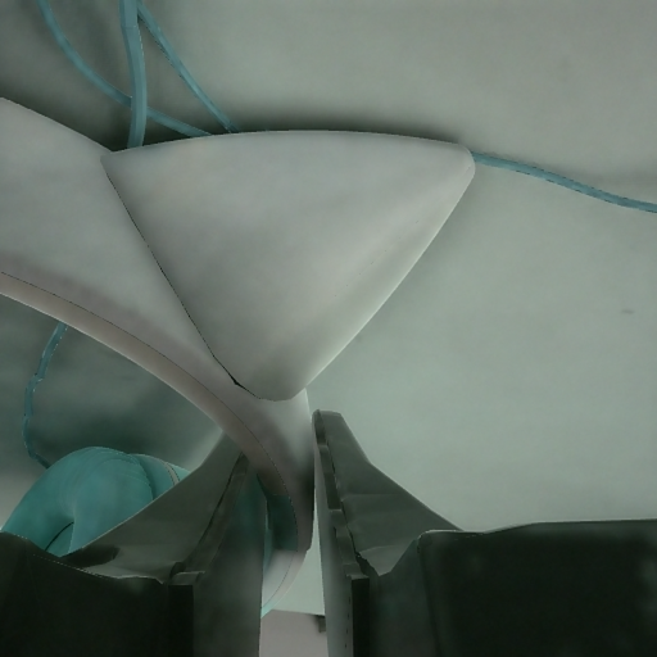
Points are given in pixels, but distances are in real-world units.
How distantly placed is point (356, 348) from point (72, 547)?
7.8 cm

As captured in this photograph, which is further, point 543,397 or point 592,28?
point 543,397

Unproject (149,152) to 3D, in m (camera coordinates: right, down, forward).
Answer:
(-0.024, -0.024, 0.088)

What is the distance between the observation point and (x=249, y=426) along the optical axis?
97 millimetres

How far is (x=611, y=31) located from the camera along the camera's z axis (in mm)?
81

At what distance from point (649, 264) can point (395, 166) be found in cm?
6.0

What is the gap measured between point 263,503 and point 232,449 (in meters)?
0.03

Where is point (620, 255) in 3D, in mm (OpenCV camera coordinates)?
(53, -13, 118)

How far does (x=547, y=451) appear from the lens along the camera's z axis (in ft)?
0.65

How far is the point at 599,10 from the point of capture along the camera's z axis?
3.10 inches

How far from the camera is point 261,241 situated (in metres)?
0.09

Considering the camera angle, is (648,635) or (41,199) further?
(41,199)

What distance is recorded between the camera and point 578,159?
9.9 cm

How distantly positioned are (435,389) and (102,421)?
0.304 ft

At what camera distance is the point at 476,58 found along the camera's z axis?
0.276 ft

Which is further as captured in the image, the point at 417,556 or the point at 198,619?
the point at 198,619

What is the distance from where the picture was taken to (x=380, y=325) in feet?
0.45
